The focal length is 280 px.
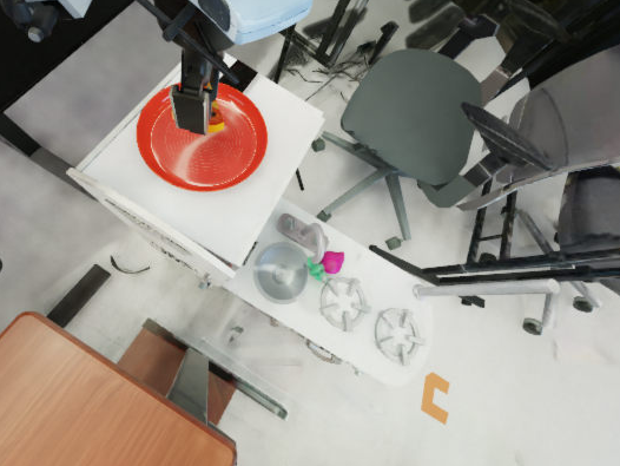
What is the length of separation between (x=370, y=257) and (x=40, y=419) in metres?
0.755

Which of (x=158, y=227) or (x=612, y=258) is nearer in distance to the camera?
(x=158, y=227)

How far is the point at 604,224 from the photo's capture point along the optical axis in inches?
46.77

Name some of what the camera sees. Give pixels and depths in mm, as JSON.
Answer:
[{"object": "pink beet", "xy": [329, 263], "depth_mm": 781}]

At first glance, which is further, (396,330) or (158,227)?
(396,330)

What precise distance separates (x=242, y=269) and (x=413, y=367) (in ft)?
1.716

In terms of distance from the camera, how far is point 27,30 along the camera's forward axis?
0.397 ft

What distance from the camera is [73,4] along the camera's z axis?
0.128 m

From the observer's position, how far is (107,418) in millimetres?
351

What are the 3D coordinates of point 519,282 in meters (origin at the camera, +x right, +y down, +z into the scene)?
(0.386, 0.080, 0.624)

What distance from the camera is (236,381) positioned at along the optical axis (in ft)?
3.430

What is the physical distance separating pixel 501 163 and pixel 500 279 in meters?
0.466

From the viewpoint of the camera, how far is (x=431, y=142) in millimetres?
1034

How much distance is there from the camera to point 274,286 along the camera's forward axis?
77.8cm

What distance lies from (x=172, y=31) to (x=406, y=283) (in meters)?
0.864

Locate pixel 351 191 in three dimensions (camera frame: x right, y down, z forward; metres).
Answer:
(0.165, -0.211, 1.294)

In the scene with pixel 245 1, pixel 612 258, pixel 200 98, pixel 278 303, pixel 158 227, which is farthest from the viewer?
pixel 612 258

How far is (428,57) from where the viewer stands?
1160mm
